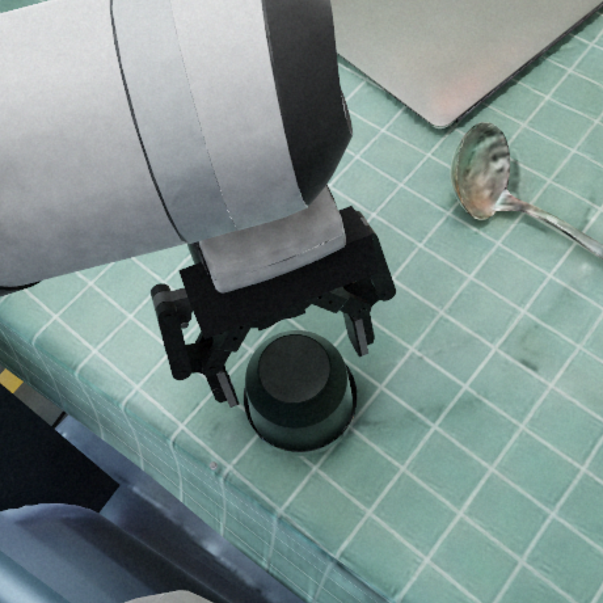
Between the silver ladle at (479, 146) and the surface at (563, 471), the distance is 261 mm.
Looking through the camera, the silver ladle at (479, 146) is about 634 mm away.
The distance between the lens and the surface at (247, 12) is 233 mm.
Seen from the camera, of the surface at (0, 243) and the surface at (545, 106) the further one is the surface at (545, 106).
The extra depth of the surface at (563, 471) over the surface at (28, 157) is 314 mm.
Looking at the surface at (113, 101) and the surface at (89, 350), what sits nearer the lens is the surface at (113, 101).
